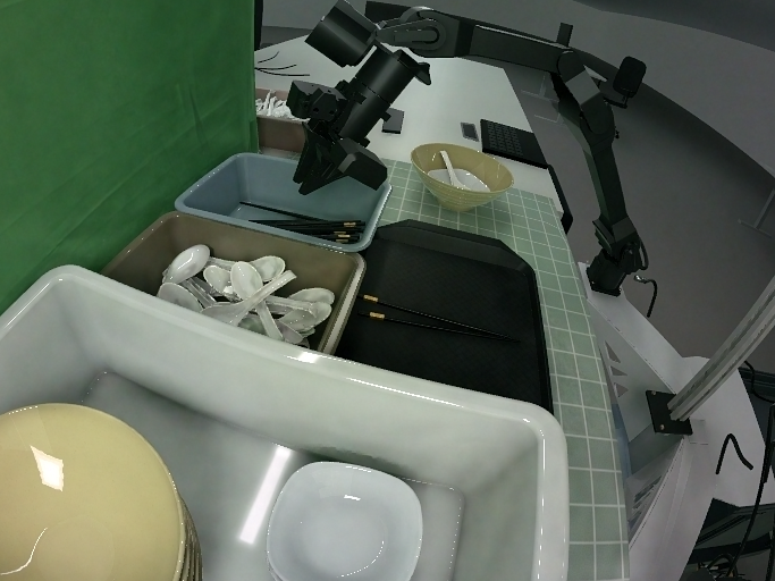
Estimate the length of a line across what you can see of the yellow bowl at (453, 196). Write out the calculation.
Real size ≈ 18.6 cm
Edge pixels: (414, 167), (507, 190)
Size in the image = √((507 - 414)² + (190 - 167)²) = 96 px
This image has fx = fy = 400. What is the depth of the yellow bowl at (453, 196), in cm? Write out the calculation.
Depth = focal length × real size / size in the image = 400 × 18.6 / 96 = 77.5 cm
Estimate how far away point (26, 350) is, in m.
0.299
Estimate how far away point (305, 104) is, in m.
0.410
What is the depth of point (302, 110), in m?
0.418
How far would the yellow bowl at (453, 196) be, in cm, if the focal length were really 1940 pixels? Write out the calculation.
Depth = focal length × real size / size in the image = 1940 × 18.6 / 96 = 375.9 cm
